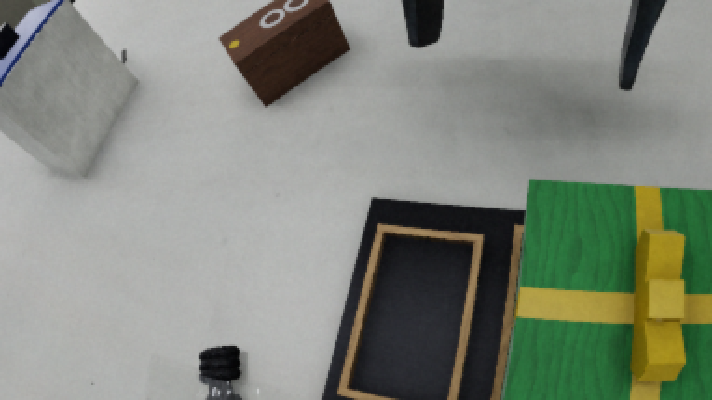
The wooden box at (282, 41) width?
76 mm
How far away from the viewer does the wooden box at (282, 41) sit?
263 mm
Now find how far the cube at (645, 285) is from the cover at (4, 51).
448 mm
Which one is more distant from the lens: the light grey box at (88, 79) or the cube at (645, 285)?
the light grey box
